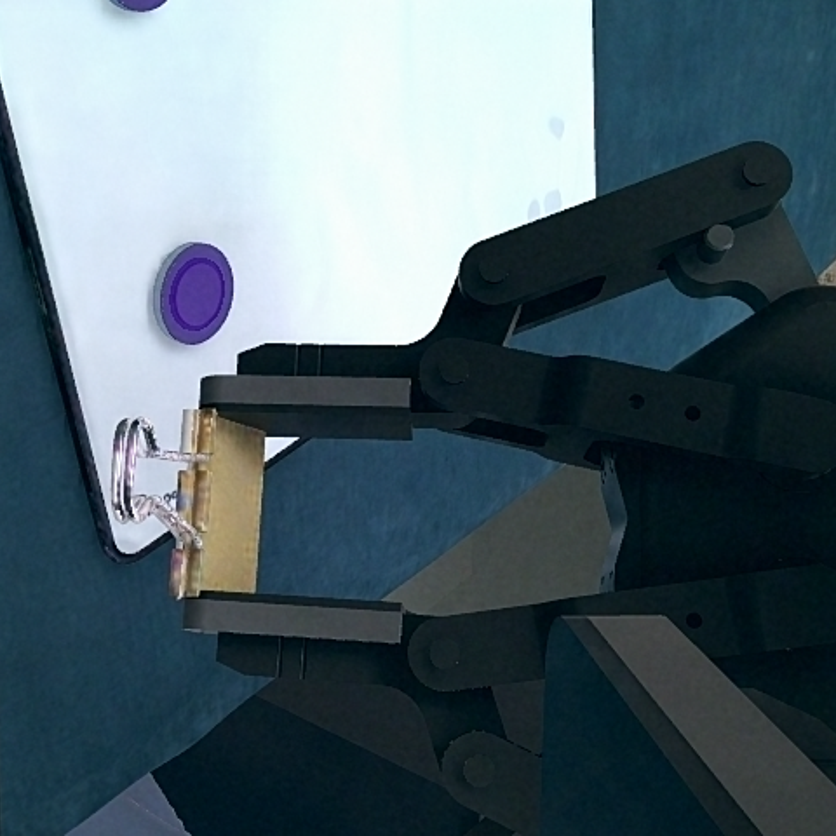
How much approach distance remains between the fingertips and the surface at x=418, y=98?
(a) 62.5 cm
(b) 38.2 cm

b

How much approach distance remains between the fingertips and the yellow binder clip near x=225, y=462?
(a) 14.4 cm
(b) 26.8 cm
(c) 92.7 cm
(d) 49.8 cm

a

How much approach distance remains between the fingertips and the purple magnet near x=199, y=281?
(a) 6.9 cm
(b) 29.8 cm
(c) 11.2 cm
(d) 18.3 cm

b

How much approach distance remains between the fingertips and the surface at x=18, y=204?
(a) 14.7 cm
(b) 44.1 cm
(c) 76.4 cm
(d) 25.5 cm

d

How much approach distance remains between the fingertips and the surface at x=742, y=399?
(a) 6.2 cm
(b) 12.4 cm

b

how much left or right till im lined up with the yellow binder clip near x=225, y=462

Left by 1.0 cm.

